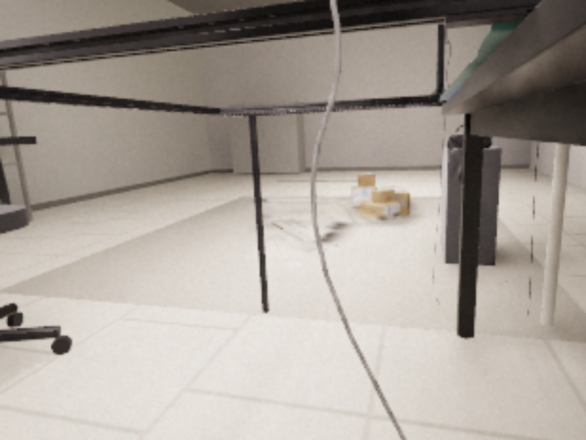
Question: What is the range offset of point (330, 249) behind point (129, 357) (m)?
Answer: ~1.02 m

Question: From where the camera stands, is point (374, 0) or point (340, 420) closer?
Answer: point (374, 0)

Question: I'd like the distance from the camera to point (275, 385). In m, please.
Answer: ~1.08 m

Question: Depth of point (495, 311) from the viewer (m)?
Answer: ~1.41 m

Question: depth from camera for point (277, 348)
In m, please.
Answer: ~1.27 m

